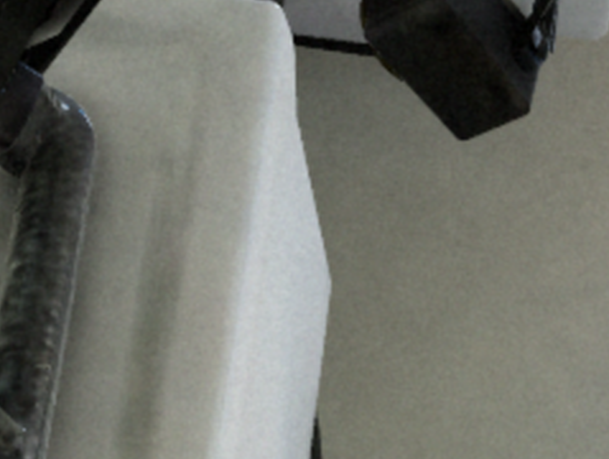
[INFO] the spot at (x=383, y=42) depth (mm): 812
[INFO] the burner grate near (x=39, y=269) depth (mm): 1039
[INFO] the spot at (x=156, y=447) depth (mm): 1008
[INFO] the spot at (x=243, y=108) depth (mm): 1086
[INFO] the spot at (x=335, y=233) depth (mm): 2235
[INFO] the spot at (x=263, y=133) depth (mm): 1083
